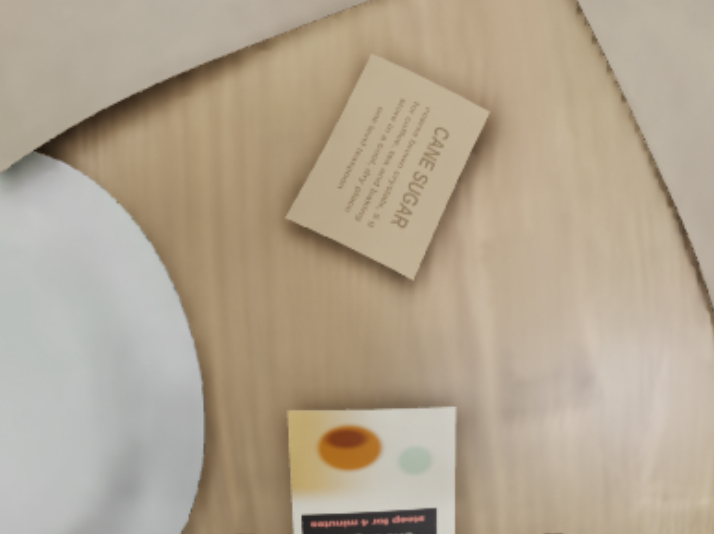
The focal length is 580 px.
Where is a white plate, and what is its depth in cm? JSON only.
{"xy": [80, 366], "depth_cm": 17.7}
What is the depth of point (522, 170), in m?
0.185
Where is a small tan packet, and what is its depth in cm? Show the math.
Position in the image: (418, 145)
Endpoints: (350, 247), (430, 81)
Size in the image = √((430 - 350)² + (247 - 81)²) = 184 px
Physical size ≈ 6.0 cm
Distance from the camera = focal length × physical size / size in the image = 580 × 6.0 / 184 = 18.9 cm
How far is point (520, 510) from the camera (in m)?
0.197
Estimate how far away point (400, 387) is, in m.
0.191
